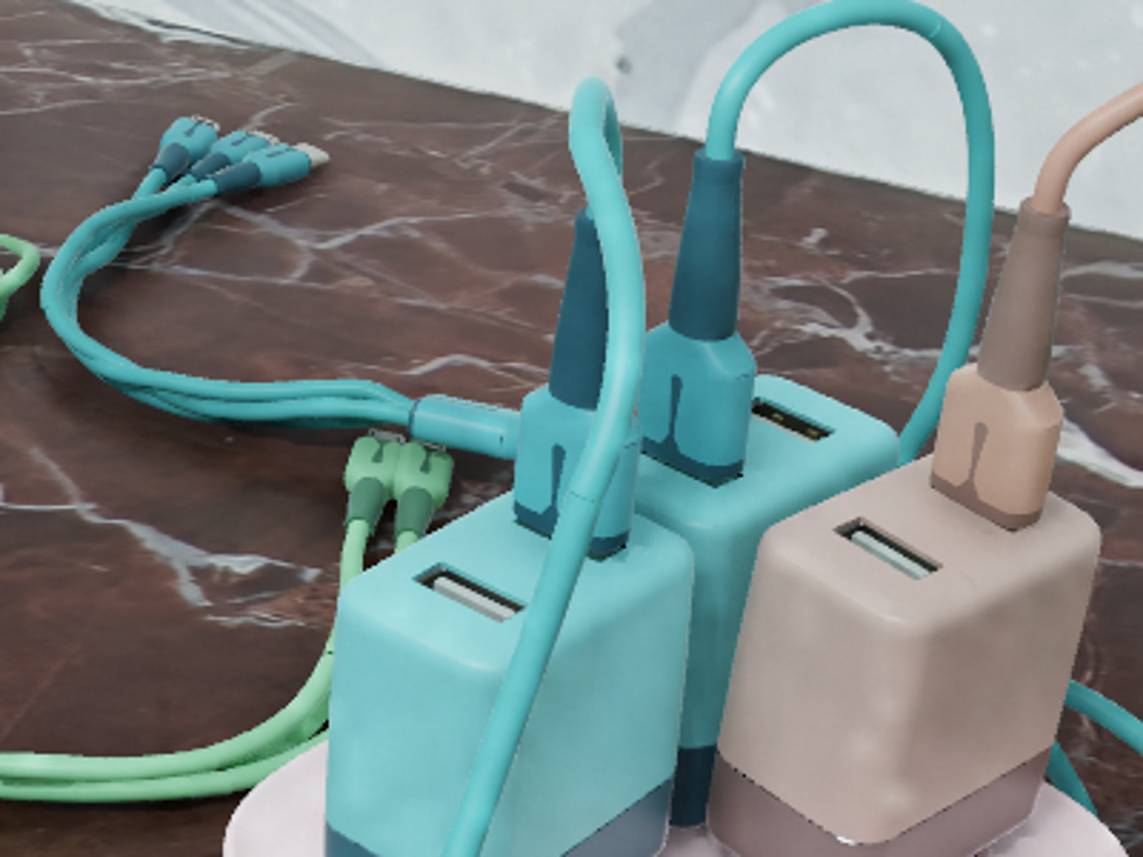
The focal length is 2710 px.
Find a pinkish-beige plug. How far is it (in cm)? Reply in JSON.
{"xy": [941, 732], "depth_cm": 32.0}
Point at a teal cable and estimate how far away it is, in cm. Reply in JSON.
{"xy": [272, 167], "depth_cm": 57.9}
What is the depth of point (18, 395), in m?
0.50
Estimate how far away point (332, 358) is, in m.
0.52
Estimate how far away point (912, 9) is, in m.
0.32
